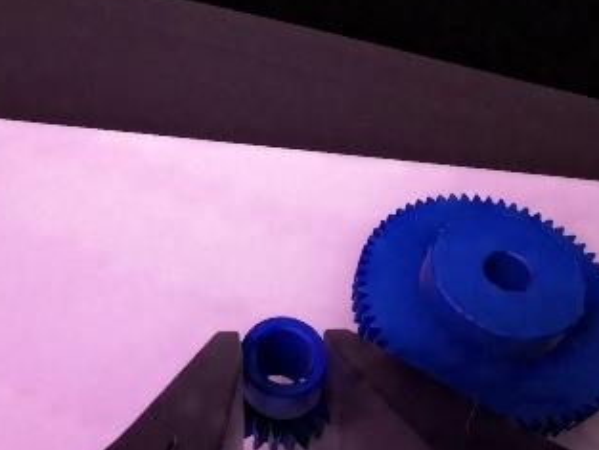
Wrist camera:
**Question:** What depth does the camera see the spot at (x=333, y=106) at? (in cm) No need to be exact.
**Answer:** Approximately 21 centimetres.

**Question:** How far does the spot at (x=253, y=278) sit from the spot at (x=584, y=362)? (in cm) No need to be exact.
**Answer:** The distance is about 8 centimetres.

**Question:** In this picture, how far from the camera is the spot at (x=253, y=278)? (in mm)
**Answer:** 160 millimetres, roughly.

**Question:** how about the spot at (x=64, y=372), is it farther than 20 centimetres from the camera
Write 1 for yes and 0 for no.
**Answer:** 0

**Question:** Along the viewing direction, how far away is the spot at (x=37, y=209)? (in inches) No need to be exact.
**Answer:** 7 inches from the camera.

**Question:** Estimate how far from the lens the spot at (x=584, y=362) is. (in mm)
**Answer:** 144 millimetres from the camera.

